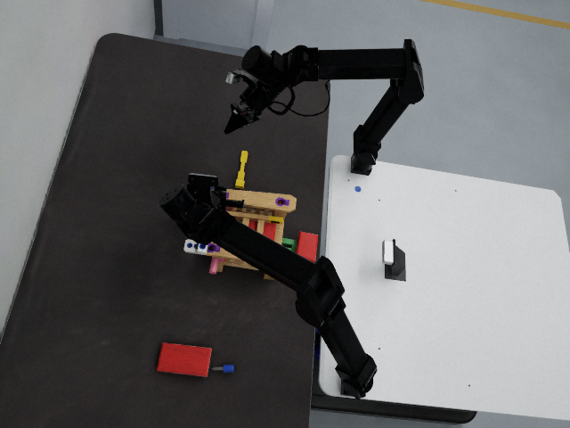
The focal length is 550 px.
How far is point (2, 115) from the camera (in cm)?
107.5
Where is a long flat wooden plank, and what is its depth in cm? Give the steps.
Location: (254, 201)
Opposite edges: (228, 195), (295, 204)
Span in the image = sqrt((295 - 228)**2 + (204 - 195)**2) = 68 px
Physical span ~ 16.8 cm
Depth = focal length * physical span / span in the image = 550 * 16.8 / 68 = 135.9 cm
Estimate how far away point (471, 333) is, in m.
1.43
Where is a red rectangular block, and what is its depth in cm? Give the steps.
Location: (187, 364)
Opposite edges: (159, 356), (210, 362)
Span in the image = sqrt((210 - 159)**2 + (362 - 356)**2) = 51 px
Physical span ~ 11.7 cm
Depth = focal length * physical span / span in the image = 550 * 11.7 / 51 = 126.2 cm
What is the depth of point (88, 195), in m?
1.42
